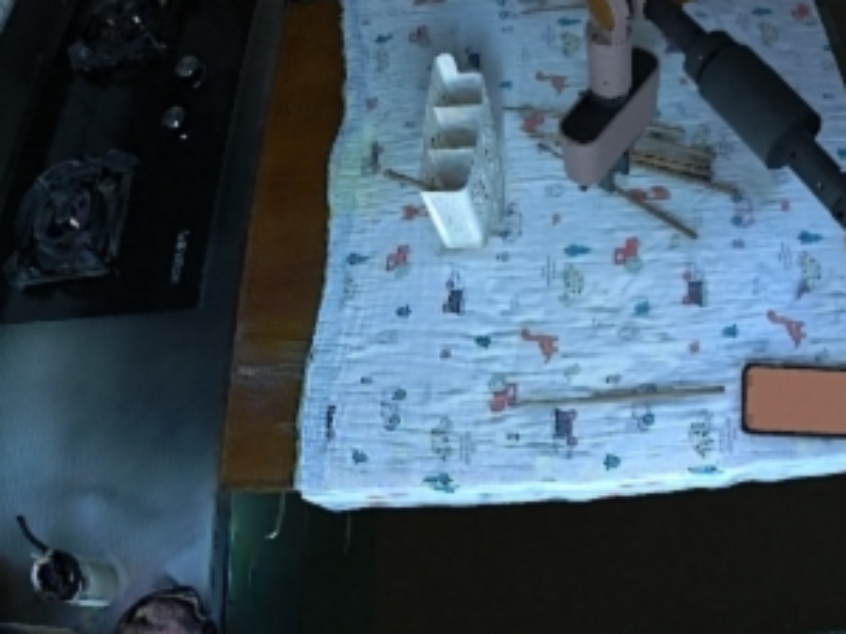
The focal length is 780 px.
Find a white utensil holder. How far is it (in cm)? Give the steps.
Pixel: (463, 164)
Opposite edges: (458, 70), (458, 250)
Size in pixels = 250 - 70 = 180 px
Actual size ≈ 22.4 cm
Depth = focal length × actual size / size in pixels = 780 × 22.4 / 180 = 97.1 cm
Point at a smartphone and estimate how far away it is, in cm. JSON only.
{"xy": [788, 407], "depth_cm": 78.3}
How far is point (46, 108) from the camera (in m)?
1.258
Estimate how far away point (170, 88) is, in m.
1.202
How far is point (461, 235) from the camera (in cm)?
91.7
